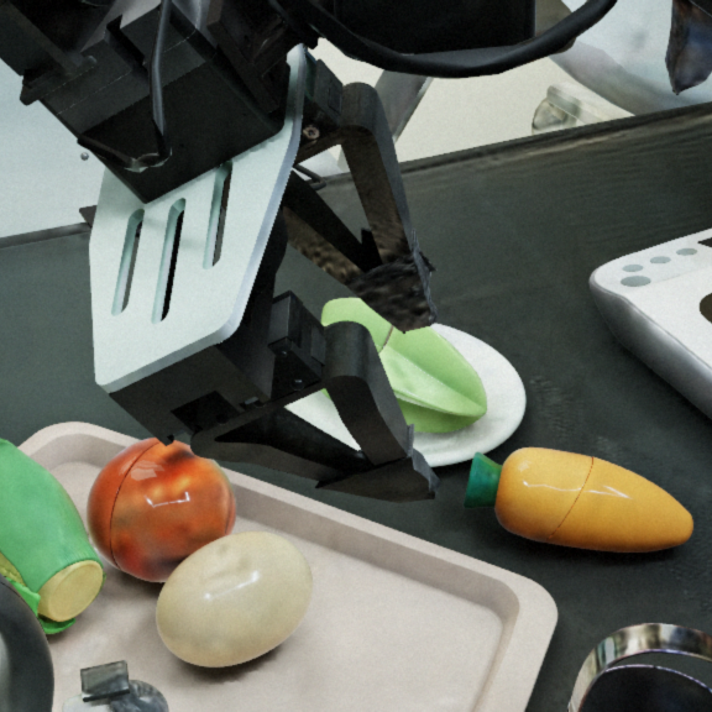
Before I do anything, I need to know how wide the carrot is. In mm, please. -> 34 millimetres
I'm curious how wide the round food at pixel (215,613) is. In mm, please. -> It measures about 57 millimetres.
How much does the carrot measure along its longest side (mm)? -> Around 84 millimetres, longest side.
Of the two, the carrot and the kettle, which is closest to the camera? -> The kettle is nearer the lens.
